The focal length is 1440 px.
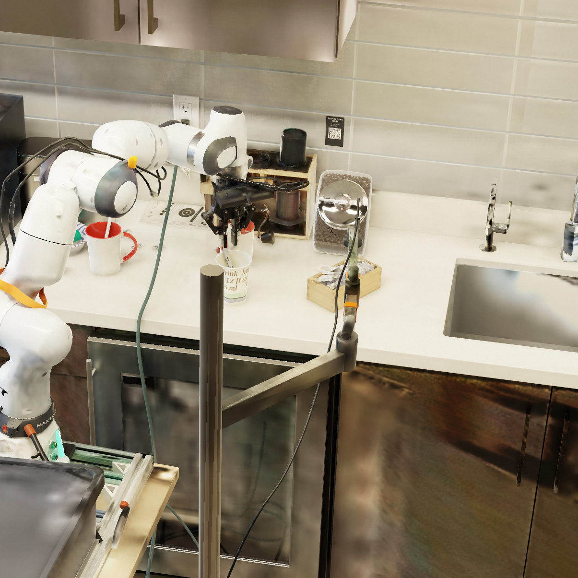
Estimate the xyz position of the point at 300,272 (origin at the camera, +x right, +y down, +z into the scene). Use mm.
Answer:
(31, -43, 3671)

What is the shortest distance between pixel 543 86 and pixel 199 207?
3.235ft

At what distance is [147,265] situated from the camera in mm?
3679

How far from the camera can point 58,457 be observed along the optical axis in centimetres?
309.7

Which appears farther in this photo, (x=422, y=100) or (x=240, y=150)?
(x=422, y=100)

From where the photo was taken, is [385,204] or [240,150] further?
[385,204]

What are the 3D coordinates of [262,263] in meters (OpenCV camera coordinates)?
(-0.069, -0.067, 3.704)

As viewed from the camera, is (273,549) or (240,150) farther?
(273,549)

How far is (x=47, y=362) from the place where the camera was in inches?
113.21

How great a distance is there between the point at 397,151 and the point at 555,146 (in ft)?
1.34

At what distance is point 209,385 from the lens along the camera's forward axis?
237.7 centimetres

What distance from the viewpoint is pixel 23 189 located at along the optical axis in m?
3.76

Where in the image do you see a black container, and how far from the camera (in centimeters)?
(294,141), 370.7 centimeters

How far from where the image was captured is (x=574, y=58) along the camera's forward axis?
3566 mm

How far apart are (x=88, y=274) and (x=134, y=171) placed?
2.362ft

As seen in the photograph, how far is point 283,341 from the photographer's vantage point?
341.5 cm

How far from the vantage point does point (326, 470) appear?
11.683 feet

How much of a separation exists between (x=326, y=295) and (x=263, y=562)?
2.456 feet
